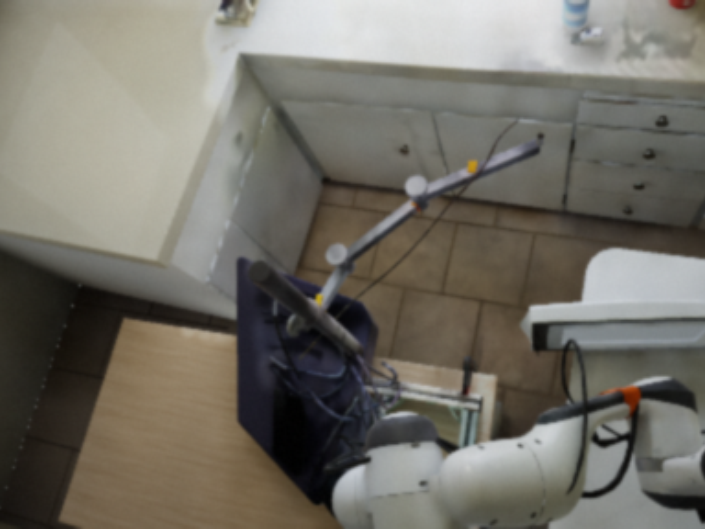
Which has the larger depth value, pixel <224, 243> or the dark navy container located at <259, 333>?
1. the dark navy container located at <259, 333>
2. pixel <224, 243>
2
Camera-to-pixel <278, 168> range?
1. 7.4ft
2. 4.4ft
1
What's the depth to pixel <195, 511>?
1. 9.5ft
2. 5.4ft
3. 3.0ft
2
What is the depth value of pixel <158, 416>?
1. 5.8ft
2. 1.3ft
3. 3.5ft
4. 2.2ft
1
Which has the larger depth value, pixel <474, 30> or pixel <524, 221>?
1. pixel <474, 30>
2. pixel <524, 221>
2
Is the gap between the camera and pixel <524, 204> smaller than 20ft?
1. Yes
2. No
1
